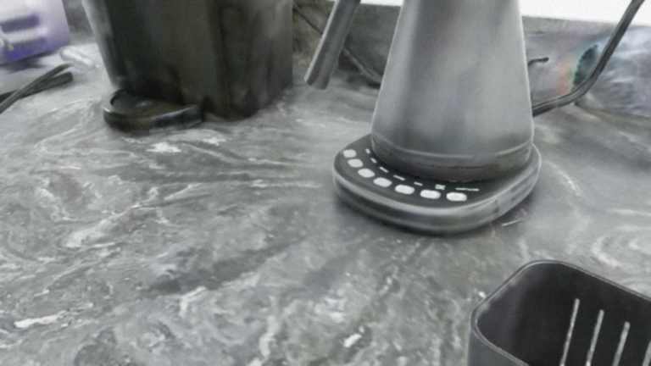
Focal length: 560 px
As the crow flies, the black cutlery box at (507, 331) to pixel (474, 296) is 14.8 centimeters.
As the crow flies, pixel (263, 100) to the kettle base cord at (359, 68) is 15.4 centimeters.
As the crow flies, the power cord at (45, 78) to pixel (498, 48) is 51.0 centimeters.
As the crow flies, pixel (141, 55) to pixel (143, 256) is 32.0 centimeters.
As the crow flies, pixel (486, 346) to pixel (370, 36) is 64.4 centimeters.
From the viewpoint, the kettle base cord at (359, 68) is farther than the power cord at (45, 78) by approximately 12.0 centimeters.
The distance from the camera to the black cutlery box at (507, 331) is 23.7 centimeters.
